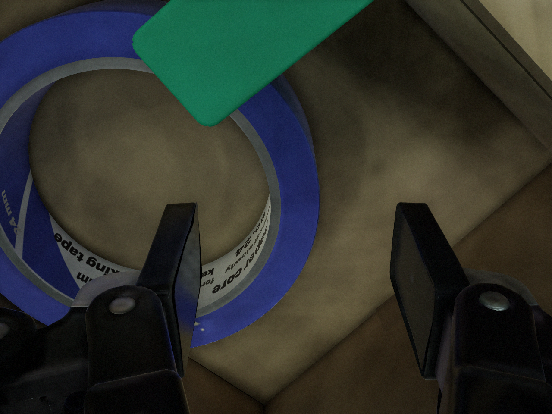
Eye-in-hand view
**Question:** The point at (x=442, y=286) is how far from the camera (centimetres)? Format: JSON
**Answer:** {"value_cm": 9.8}

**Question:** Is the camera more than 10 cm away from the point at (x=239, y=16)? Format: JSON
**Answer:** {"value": false}

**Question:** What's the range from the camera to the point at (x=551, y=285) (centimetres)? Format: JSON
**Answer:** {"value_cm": 14.3}

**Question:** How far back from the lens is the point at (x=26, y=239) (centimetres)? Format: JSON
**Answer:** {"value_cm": 16.3}

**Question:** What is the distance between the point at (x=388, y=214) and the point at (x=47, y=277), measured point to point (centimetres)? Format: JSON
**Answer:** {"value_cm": 10.8}

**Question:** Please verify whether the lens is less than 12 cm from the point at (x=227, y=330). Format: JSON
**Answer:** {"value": false}

